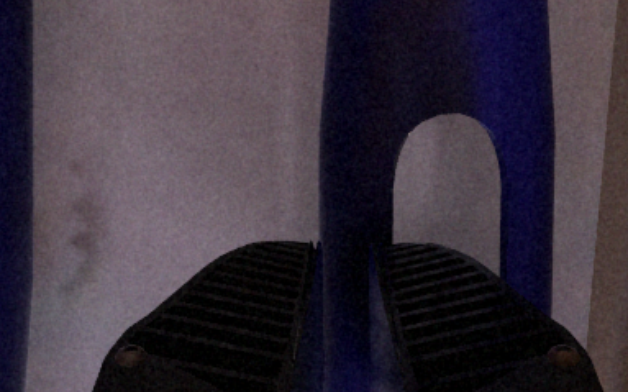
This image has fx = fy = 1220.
[request] Report the depth value at the spot at (x=387, y=140).
1) 9 cm
2) 18 cm
3) 2 cm
4) 4 cm
[reply] 2) 18 cm
[request] Can you estimate how far the spot at (x=387, y=140) is from the spot at (x=76, y=61)?
1) 5 cm
2) 10 cm
3) 3 cm
[reply] 1) 5 cm
[request] whether the spot at (x=210, y=292) is farther from the viewer than the spot at (x=586, y=177)
1) No
2) Yes
[reply] 1) No
[request] How far from the camera would you say the spot at (x=259, y=123) is?
1) 11 cm
2) 21 cm
[reply] 2) 21 cm
[request] How far from the camera would you say the spot at (x=325, y=81) is?
1) 39 cm
2) 19 cm
[reply] 2) 19 cm
[request] Depth reading at the spot at (x=76, y=61)?
1) 42 cm
2) 20 cm
[reply] 2) 20 cm
[request] Tell me the distance between the camera and the spot at (x=140, y=94).
1) 44 cm
2) 9 cm
3) 20 cm
4) 96 cm
[reply] 3) 20 cm
